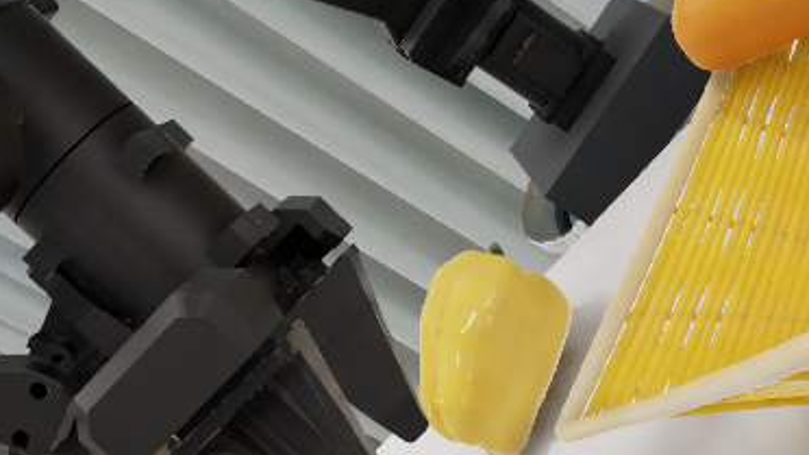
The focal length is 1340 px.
**Question:** I'm wondering whether the yellow pepper at 505,314 is less wide than 1.8 in.
**Answer:** no

**Question:** Could you estimate how far the yellow pepper at 505,314 is from the camera?
**Answer:** The yellow pepper at 505,314 sits about 25.1 in away.

